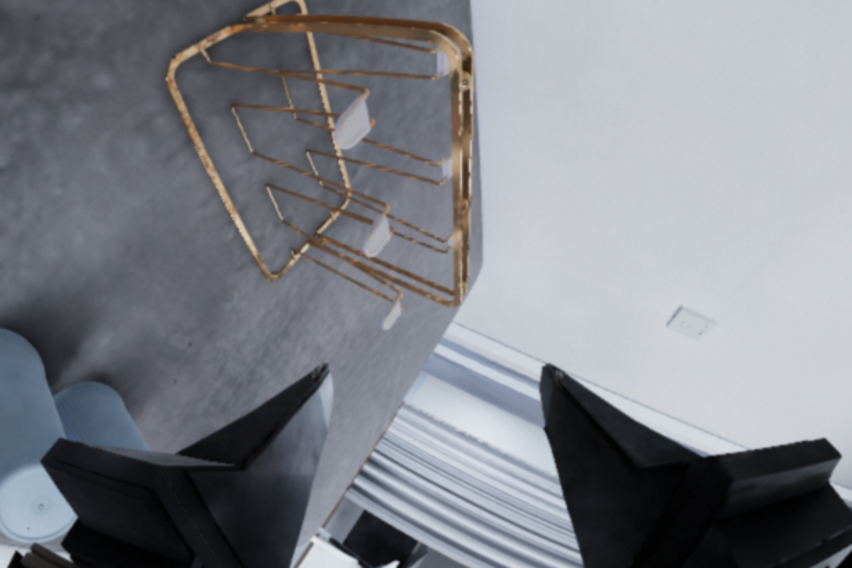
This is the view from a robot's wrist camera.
### What left/right and up/down correction puts the gold wire cup holder near (459,68) dead ahead of the jaws in cm? Leave out the unit. Positive means right and down.
+1, -10

### Relative to the gripper's current aim, how far over and up or down is the spot at (201,379) in cm? Leave out the unit. Use signs: + is right and down.
-22, +14

### Up or down in my own frame, to aim at the spot at (286,62)?
up

### hmm, the spot at (286,62)... left of my hand or right?
left

